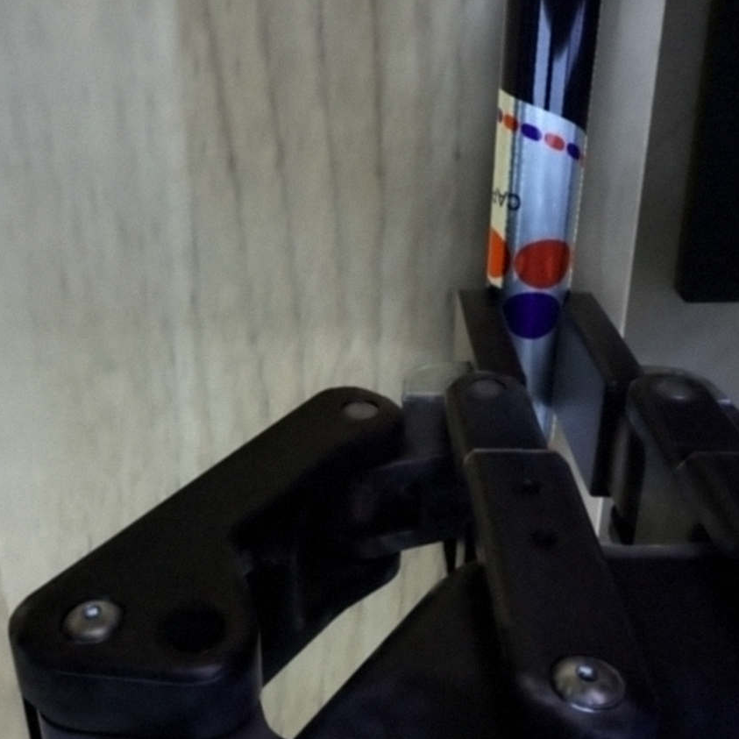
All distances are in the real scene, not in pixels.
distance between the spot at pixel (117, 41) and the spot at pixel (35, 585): 13 cm
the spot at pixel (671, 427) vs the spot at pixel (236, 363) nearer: the spot at pixel (671, 427)
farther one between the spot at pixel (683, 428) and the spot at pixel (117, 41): the spot at pixel (117, 41)
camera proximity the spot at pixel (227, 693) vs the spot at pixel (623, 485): the spot at pixel (227, 693)
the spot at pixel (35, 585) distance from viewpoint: 21 cm
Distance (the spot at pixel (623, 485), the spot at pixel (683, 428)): 2 cm
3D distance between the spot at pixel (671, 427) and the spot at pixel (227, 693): 7 cm
